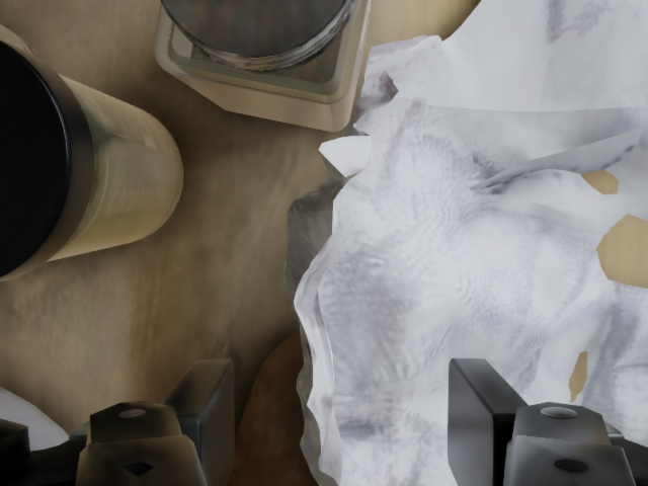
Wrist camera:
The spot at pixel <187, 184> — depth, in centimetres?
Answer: 24.3
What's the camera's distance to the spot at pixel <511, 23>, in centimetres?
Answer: 22.0
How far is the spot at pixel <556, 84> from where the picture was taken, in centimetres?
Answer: 22.5
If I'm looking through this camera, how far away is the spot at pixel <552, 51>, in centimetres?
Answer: 22.0
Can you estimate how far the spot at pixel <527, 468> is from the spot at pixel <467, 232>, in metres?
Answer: 0.172
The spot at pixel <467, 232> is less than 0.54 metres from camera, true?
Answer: Yes.
